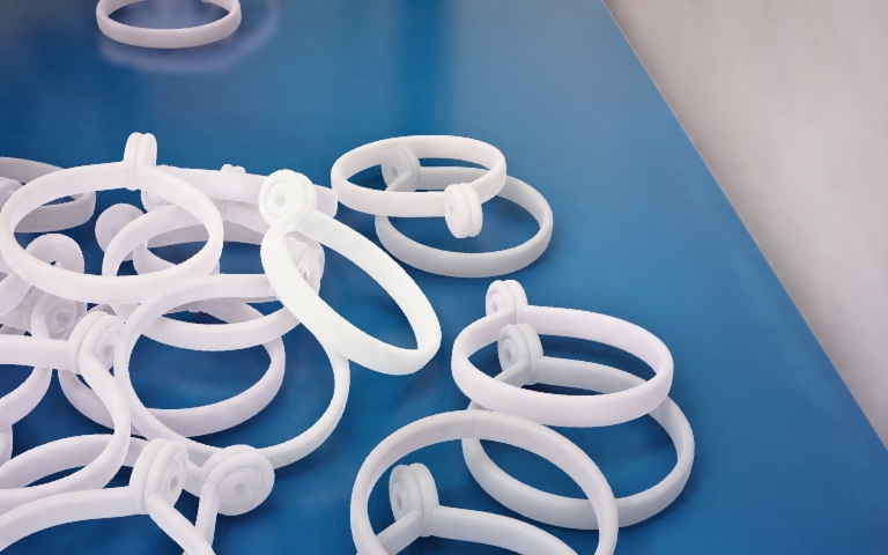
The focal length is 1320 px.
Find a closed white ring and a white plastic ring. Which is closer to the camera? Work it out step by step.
Closed white ring: pixel (80, 289), depth: about 25.8 cm
White plastic ring: pixel (594, 490), depth: about 22.6 cm
Comparison: 22.6 < 25.8
Closer to the camera: white plastic ring
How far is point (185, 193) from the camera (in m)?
0.286
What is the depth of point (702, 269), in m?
0.323
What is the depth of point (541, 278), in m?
0.315
